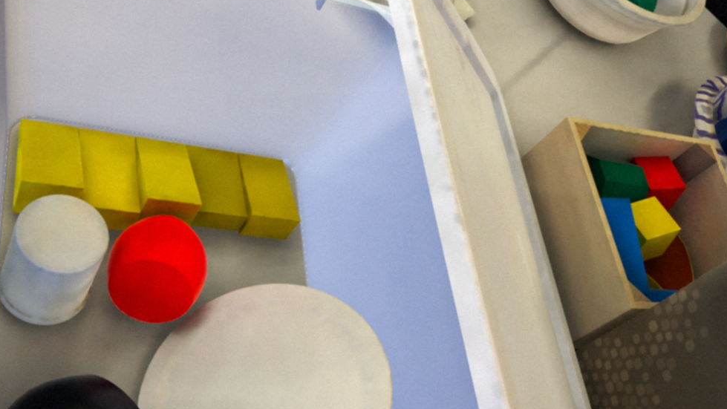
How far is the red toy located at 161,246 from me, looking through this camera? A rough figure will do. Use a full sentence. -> The red toy located at 161,246 has a depth from the camera of 38 cm.
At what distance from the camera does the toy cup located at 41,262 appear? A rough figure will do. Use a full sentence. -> The toy cup located at 41,262 has a depth from the camera of 34 cm.
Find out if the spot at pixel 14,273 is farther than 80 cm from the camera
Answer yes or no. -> No
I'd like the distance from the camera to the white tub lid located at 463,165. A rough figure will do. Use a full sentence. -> The camera is separated from the white tub lid located at 463,165 by 41 cm.
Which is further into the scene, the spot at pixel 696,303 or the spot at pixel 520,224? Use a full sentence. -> Between the spot at pixel 696,303 and the spot at pixel 520,224, the greater distance from the camera belongs to the spot at pixel 520,224.
